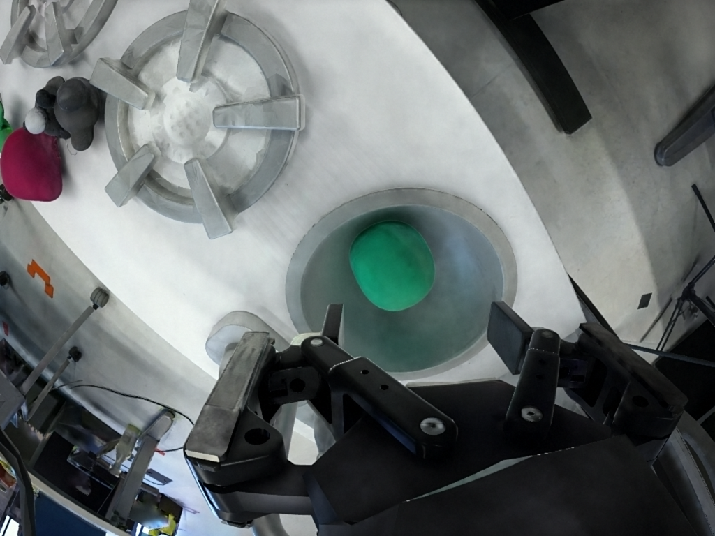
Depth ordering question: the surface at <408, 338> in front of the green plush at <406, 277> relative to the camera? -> No
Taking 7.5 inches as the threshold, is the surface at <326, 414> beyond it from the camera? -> No
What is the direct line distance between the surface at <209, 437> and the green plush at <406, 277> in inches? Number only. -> 6.9
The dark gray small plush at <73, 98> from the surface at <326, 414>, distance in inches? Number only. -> 8.5
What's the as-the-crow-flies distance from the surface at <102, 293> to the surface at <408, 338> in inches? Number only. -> 37.5
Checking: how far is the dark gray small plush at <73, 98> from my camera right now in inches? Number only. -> 4.9
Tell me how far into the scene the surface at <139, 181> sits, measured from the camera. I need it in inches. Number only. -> 6.6
